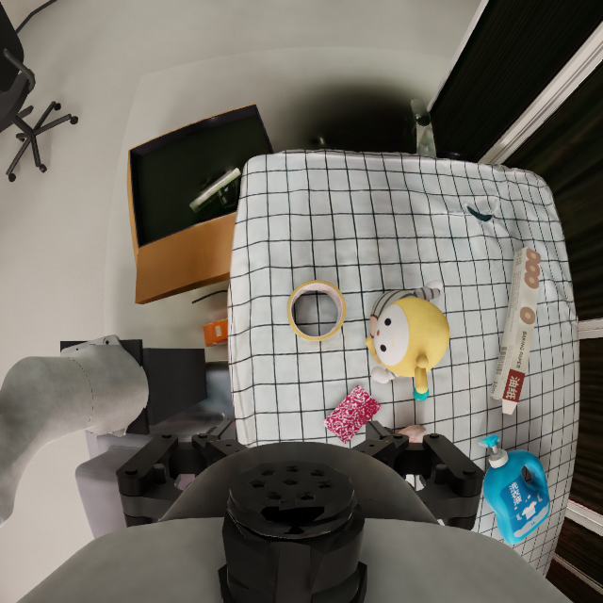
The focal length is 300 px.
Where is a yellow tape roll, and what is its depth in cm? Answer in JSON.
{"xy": [334, 290], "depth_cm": 44.3}
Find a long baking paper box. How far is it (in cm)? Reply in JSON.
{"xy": [519, 326], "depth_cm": 44.5}
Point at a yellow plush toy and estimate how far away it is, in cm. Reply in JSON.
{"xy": [415, 323], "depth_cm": 34.2}
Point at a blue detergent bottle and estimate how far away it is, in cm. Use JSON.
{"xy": [506, 498], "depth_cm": 38.0}
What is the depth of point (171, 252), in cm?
79.5
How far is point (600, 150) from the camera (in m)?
0.371
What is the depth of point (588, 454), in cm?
45.9
